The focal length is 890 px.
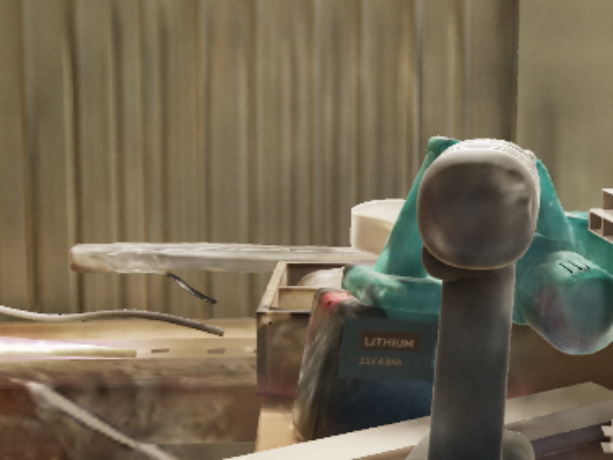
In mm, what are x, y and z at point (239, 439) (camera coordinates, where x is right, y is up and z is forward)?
(-123, -390, 1714)

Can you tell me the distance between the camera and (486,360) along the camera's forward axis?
1.502 ft

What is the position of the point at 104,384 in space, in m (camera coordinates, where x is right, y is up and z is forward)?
(-0.371, -0.283, 1.699)

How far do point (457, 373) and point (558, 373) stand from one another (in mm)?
388

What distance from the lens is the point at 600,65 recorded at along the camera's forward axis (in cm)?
169.8

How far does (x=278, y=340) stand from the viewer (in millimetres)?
824

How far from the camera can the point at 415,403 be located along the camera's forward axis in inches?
28.46

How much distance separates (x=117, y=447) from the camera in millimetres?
1716

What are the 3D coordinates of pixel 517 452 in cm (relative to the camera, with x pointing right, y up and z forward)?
(11.8, -12.3, 50.0)

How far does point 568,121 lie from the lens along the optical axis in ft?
5.637

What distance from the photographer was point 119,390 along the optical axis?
1.695m

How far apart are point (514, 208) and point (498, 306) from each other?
0.190 ft

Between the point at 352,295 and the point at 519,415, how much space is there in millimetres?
162

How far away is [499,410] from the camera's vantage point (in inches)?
18.17

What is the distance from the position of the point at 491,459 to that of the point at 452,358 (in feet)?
0.175

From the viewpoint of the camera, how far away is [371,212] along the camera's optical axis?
3.882 feet
